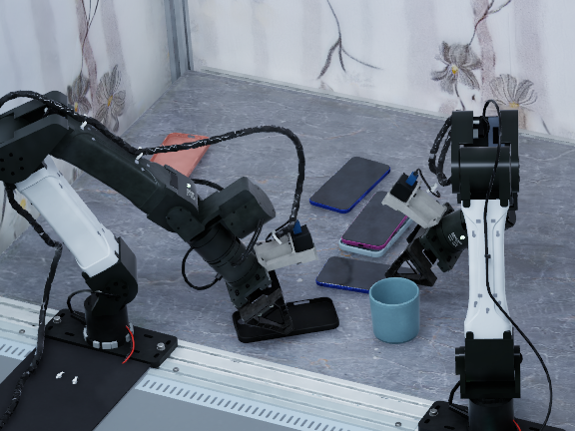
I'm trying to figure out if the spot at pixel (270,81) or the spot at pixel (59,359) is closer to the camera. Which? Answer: the spot at pixel (59,359)
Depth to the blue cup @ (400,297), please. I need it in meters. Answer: 4.48 m
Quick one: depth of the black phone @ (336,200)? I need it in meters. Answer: 4.77 m
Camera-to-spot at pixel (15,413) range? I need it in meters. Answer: 4.35 m
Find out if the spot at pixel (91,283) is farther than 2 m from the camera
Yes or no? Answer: yes
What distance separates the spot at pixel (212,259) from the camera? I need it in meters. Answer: 4.40 m
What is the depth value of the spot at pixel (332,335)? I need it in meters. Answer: 4.47 m
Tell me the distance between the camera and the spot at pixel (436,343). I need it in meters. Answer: 4.44 m
